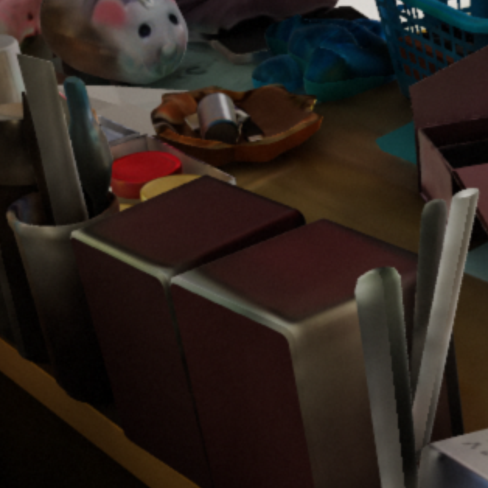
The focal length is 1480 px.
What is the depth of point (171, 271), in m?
0.792
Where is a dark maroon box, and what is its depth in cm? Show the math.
Position in the image: (226, 216)
Edge pixels: (123, 431), (206, 174)
Apparent size = √((206 - 123)² + (431 - 174)²) = 270 px
Physical size ≈ 16.6 cm
Depth = focal length × physical size / apparent size = 1480 × 16.6 / 270 = 91.0 cm
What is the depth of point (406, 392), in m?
0.675
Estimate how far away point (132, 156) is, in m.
1.176
